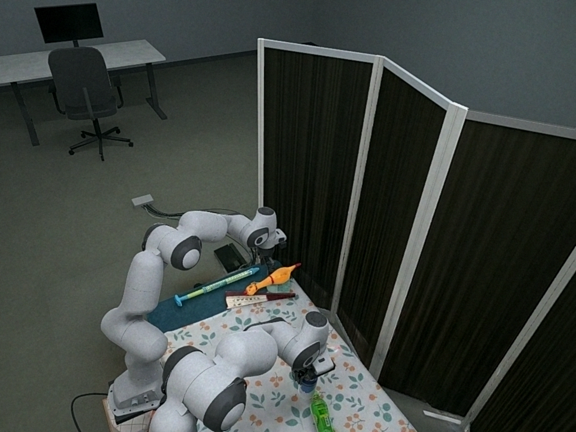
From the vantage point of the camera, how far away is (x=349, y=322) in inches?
99.24

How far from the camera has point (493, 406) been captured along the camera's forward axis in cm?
194.2

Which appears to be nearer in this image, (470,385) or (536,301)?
(536,301)

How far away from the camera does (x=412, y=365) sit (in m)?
2.136

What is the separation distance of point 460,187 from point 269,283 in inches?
38.41

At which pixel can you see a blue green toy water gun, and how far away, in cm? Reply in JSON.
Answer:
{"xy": [226, 282], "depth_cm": 202.6}

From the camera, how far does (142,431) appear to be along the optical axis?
1.737 metres

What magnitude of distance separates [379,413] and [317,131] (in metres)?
1.246

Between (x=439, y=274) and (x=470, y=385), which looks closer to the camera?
(x=439, y=274)

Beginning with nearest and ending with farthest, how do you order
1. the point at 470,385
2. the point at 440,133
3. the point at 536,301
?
the point at 440,133, the point at 536,301, the point at 470,385

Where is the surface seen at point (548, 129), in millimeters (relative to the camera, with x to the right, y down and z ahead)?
(787, -261, 1254)

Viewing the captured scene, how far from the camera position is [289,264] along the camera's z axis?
2.596 m

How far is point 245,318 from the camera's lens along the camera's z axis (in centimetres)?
188.9

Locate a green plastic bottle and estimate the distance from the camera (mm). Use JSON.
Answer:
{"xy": [323, 418], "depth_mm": 1484}

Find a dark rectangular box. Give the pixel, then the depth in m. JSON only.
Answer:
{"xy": [223, 255], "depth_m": 3.174}

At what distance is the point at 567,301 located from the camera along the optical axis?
1470 millimetres

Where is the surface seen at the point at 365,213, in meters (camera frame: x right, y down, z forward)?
(0.391, -0.013, 2.079)

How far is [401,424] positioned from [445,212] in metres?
0.805

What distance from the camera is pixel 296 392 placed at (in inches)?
63.95

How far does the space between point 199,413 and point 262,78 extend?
1479mm
